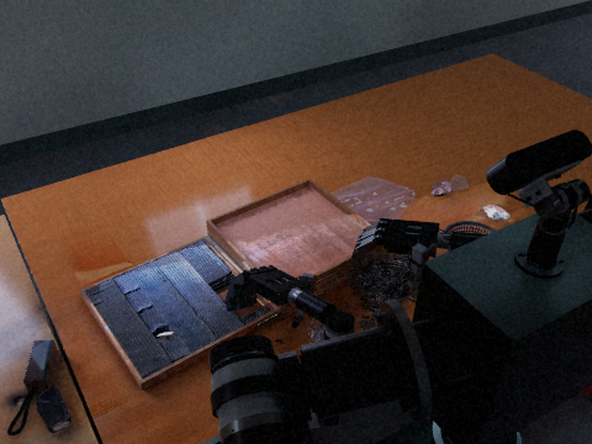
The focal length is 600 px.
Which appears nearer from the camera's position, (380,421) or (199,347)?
(199,347)

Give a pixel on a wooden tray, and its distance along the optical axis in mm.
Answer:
(190, 359), 1507 mm

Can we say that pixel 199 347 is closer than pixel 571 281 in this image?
No

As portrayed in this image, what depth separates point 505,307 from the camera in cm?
79.8

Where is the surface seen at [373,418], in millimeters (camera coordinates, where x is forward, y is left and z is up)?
(2268, -289, -739)

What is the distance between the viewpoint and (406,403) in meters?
0.819

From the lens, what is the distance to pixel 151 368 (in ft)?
4.845

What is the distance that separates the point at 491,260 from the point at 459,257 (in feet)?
0.148

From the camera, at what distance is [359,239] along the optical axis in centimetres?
157.9

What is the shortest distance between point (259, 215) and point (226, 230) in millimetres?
124

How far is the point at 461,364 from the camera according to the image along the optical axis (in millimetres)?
809

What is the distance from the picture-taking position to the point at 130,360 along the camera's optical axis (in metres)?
1.489

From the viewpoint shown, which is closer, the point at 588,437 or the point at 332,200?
the point at 332,200

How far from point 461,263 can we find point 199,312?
3.040 feet

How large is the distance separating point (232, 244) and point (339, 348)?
0.980 meters

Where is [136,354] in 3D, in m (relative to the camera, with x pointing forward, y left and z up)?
(1.509, 0.401, -0.333)

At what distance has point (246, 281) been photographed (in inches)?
61.29

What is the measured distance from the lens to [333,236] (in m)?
1.824
